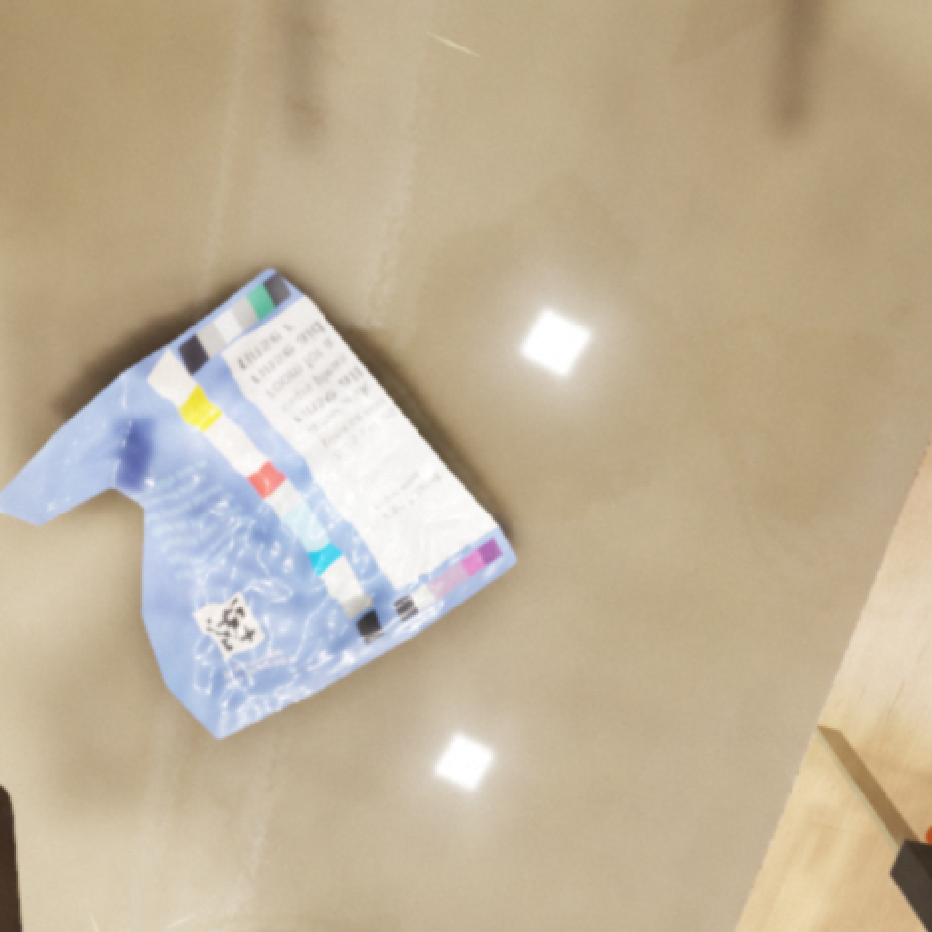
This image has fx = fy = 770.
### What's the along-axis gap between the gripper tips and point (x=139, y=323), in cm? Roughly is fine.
Approx. 8 centimetres.

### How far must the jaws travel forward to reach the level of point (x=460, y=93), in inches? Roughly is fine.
That'd be 3 inches.

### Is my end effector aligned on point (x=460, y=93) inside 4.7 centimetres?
no

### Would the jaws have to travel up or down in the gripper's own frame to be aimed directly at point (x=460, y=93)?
It's up.

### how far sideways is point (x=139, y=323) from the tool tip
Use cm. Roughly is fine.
Roughly 8 centimetres left.

